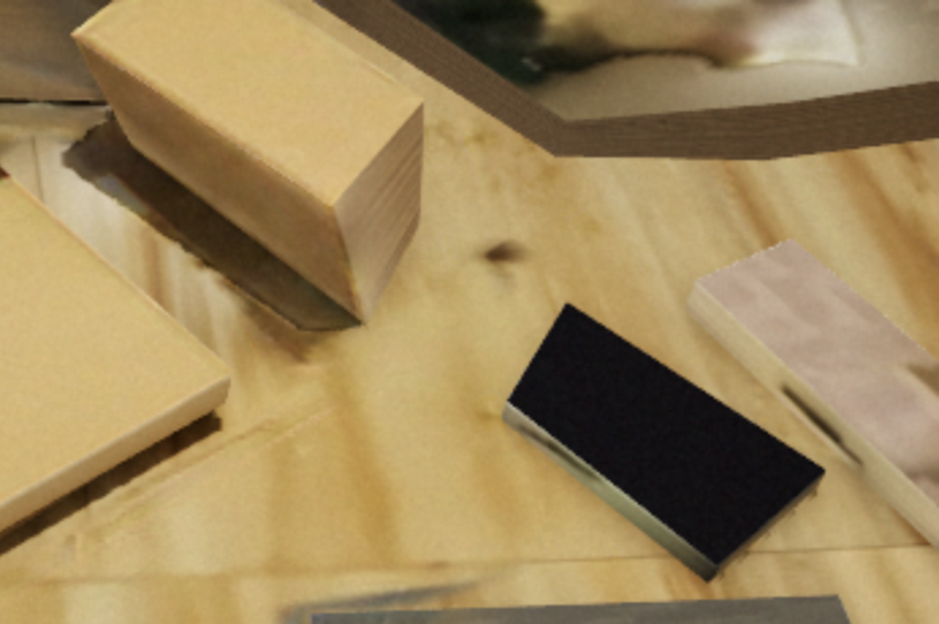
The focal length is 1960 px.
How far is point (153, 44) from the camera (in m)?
1.047
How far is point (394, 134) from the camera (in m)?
1.023
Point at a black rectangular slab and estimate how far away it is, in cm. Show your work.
Pixel: (674, 427)
Edge pixels: (525, 369), (771, 528)
Span in pixels = √((771 − 525)² + (528 − 369)²) = 293 px
Actual span ≈ 15.1 cm
Depth = focal length × actual span ÷ span in pixels = 1960 × 15.1 ÷ 293 = 101.0 cm
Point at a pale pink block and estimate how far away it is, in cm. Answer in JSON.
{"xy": [801, 354], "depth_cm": 106.3}
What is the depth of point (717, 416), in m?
1.032
